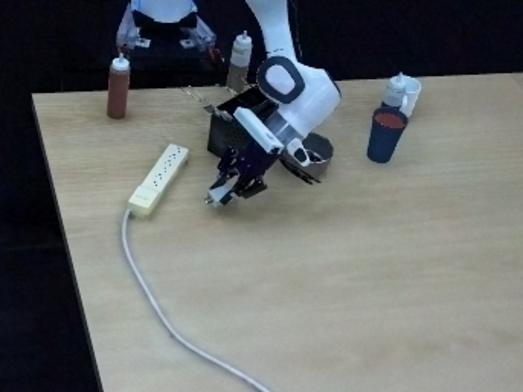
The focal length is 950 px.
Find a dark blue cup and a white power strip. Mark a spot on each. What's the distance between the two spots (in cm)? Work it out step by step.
Dark blue cup: at (380, 138), depth ≈ 230.3 cm
White power strip: at (144, 194), depth ≈ 210.1 cm
Difference across the image ≈ 57.8 cm
Depth difference = 230.3 - 210.1 = 20.2 cm
Total distance = sqrt(difference across the image^2 + depth difference^2) = sqrt(57.8^2 + 20.2^2) = 61.2 cm
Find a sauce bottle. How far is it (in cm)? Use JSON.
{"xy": [119, 96], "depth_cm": 230.8}
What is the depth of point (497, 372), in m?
1.883
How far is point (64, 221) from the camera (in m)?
2.053
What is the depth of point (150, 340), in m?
1.831
